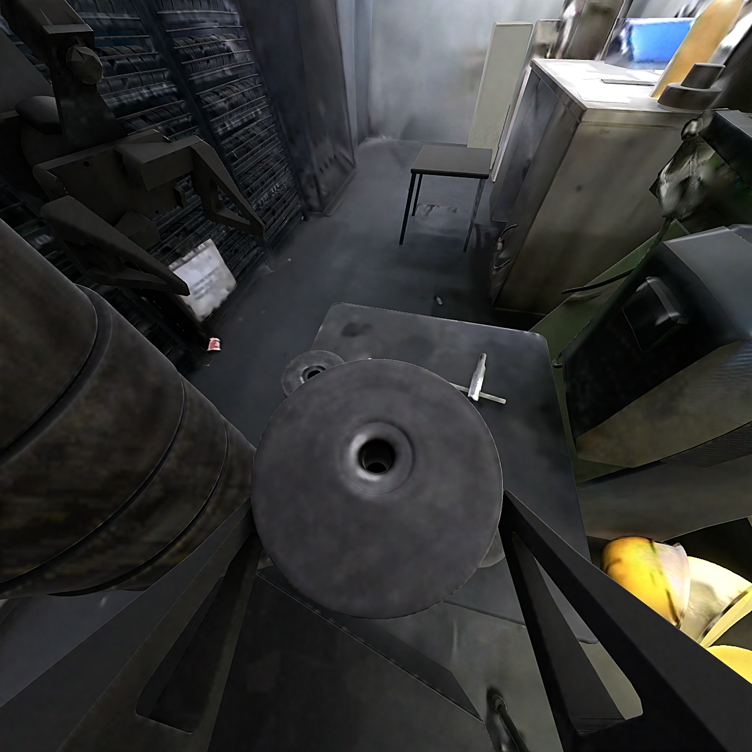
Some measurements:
The spot at (439, 332) left of the gripper? Write 1 for yes and 0 for no.
0

left or right of the jaws: the spot at (429, 339)
Reply in plain English.
The lateral correction needed for the spot at (429, 339) is to the right.

How far sideways must you move the gripper to be aligned with the spot at (518, 385), in mm? Reply in plain English.
The off-center distance of the spot at (518, 385) from the gripper centerline is 227 millimetres right.

Forward gap along the gripper's axis between gripper tips and the spot at (439, 332), in mm? Reply in plain English.
Moving straight along its axis, the tool tip reaches the level of the spot at (439, 332) after 386 millimetres.

Estimate depth: the spot at (429, 339). Answer in mm. Reply in plain English.
From the look of it, the spot at (429, 339) is 471 millimetres from the camera.

Along the approach vector, what's the offset from the TCP to the spot at (518, 385), in mm? Reply in plain English.
The forward distance from the fingertips along the gripper's axis to the spot at (518, 385) is 279 millimetres.

